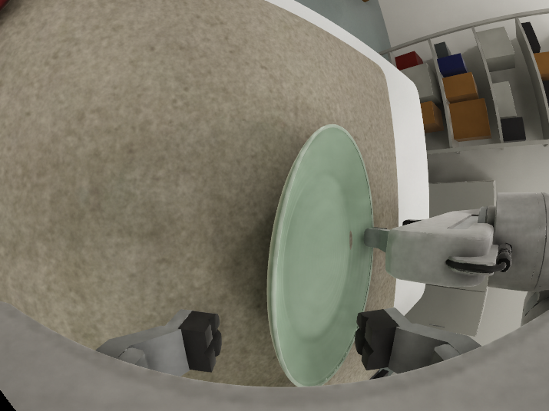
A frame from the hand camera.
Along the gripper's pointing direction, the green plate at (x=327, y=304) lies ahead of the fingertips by 0.087 m.
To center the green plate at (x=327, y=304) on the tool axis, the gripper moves 0.031 m to the right and 0.032 m down.
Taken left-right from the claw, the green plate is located 0.031 m to the right.
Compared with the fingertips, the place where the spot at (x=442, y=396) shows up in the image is lower.
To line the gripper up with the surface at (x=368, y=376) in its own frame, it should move 0.114 m to the right and 0.203 m down.
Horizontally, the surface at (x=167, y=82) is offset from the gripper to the left.
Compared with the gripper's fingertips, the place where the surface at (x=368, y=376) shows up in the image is lower.
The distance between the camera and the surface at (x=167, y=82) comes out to 0.116 m.
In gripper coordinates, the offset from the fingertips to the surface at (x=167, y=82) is 0.068 m to the left, 0.116 m up and 0.032 m forward.
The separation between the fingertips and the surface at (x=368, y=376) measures 0.294 m.
